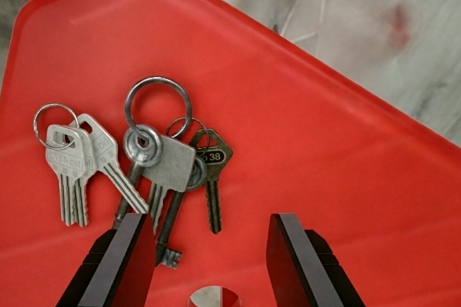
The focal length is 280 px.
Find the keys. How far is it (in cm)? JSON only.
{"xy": [168, 154], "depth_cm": 12.2}
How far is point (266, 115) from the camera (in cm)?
12.1
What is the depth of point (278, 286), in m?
0.080
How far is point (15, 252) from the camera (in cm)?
15.1
